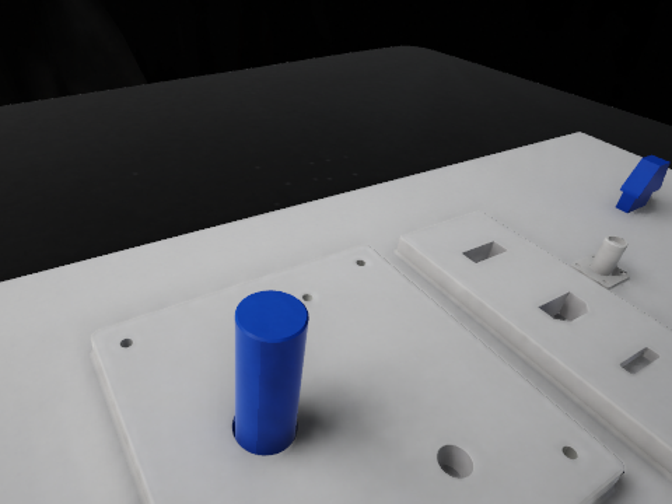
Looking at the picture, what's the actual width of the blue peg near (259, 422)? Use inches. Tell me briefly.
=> The span of the blue peg near (259, 422) from edge to edge is 0.6 in.
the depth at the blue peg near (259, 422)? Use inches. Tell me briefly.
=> In camera coordinates, the blue peg near (259, 422) has a depth of 4.6 in.
